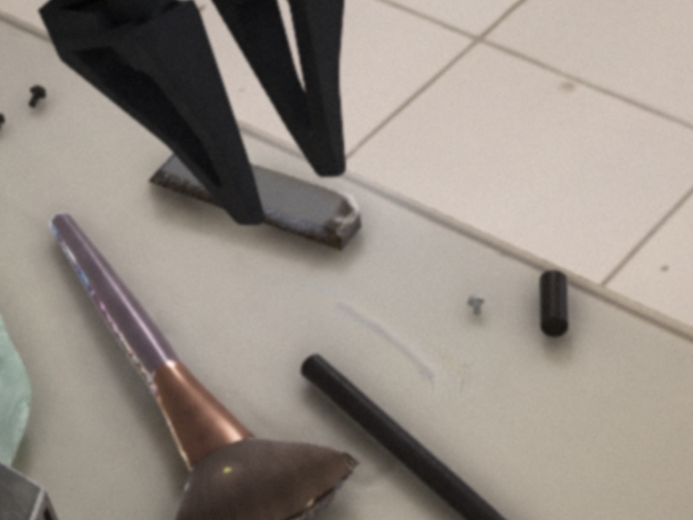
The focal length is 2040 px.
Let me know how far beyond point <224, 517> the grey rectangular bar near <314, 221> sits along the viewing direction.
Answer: Estimated 0.110 metres.
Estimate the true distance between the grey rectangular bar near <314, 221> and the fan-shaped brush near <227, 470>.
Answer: About 0.128 metres apart.
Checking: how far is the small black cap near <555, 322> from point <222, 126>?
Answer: About 0.158 metres apart.
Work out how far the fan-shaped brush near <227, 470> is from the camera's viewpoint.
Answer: 0.634 metres or so.
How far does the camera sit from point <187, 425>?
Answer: Around 0.660 metres.
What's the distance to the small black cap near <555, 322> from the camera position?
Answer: About 0.690 metres from the camera.
